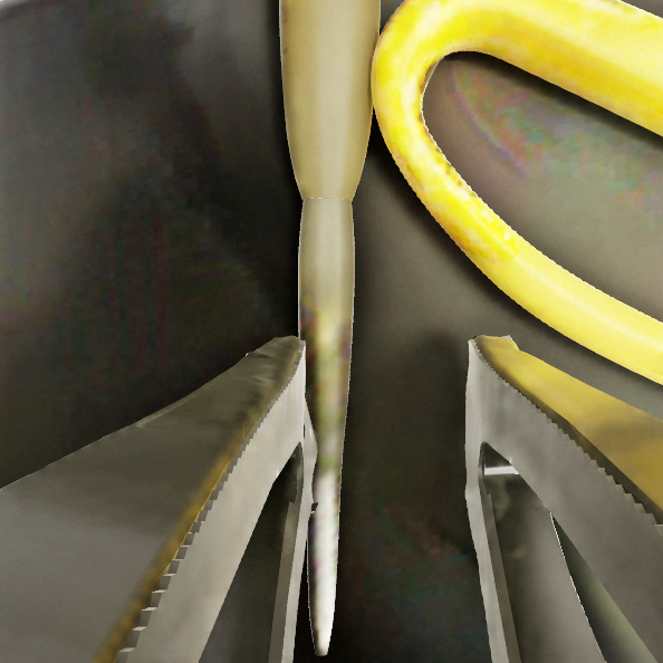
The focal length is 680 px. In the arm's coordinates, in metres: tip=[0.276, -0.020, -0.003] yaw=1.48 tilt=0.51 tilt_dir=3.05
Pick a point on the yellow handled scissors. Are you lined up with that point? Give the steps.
Yellow handled scissors: at (463, 1)
Going straight down, the gripper lands at: (382, 374)
Gap right in the picture ≈ 0.010 m
Gap up in the picture ≈ 0.048 m
Picture right, in the arm's axes = (cos(yaw), sin(yaw)) = (cos(1.48), sin(1.48)) = (0.091, 0.996)
Picture up, in the arm's axes = (-sin(yaw), cos(yaw)) = (-0.996, 0.091)
Move = gap right × picture right + gap up × picture up = 0.010 × (0.091, 0.996) + 0.048 × (-0.996, 0.091) = (-0.047, 0.014) m
Target = tip + move = (0.276, -0.020) + (-0.047, 0.014) = (0.229, -0.006) m
Distance to move = √((-0.047)² + 0.014²) = 0.049 m
Lined up (within 0.02 m)? 0.049 ≥ 0.02, so no
